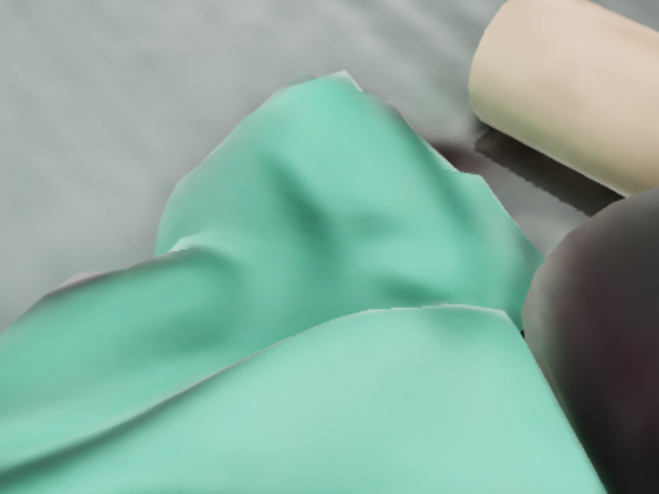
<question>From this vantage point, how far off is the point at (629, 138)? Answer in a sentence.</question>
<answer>The point at (629, 138) is at a depth of 7.7 inches.</answer>
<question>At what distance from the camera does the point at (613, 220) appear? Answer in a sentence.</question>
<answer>The depth of the point at (613, 220) is 6.8 inches.</answer>
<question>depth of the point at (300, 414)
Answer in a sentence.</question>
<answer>The z-distance from the camera to the point at (300, 414) is 6.0 inches.</answer>
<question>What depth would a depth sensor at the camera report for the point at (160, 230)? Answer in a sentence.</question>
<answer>From the lens, the point at (160, 230) is about 7.9 inches away.</answer>
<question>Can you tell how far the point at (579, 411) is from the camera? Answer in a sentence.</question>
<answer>In this image, the depth of the point at (579, 411) is roughly 6.6 inches.</answer>
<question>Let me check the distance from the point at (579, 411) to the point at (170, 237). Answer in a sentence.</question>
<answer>Measured in 3D, the distance from the point at (579, 411) to the point at (170, 237) is 2.1 inches.</answer>
